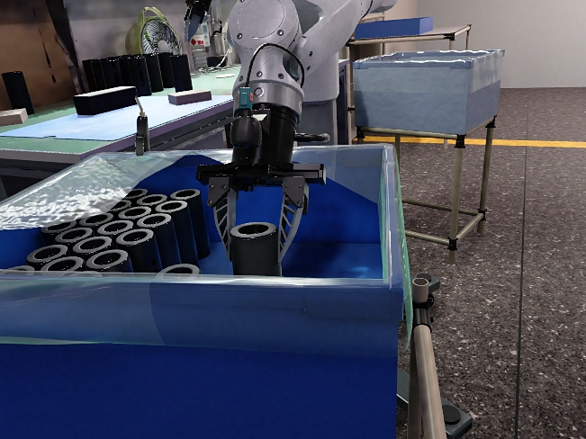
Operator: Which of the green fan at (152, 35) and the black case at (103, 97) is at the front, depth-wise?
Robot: The black case
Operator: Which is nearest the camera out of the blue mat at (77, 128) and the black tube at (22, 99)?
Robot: The blue mat
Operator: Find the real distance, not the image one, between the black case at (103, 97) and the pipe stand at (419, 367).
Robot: 0.97 metres
